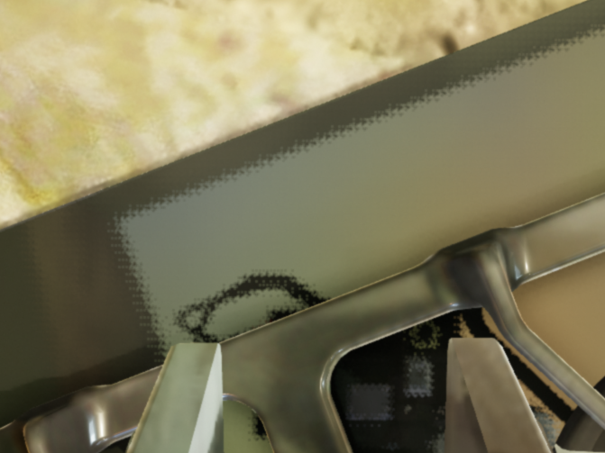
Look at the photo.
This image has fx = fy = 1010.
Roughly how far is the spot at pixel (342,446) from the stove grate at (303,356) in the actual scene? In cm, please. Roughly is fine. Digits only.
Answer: 3
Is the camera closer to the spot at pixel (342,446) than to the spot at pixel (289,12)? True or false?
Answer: True.
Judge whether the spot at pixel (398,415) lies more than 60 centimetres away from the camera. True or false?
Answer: False.
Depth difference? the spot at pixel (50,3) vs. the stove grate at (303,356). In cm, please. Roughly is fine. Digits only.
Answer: 5
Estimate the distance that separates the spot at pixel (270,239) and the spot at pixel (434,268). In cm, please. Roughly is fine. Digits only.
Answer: 6
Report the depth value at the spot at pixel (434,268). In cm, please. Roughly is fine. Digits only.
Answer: 29
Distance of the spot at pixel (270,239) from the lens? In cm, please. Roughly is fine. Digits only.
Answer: 33
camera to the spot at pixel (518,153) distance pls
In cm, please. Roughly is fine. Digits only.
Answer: 32
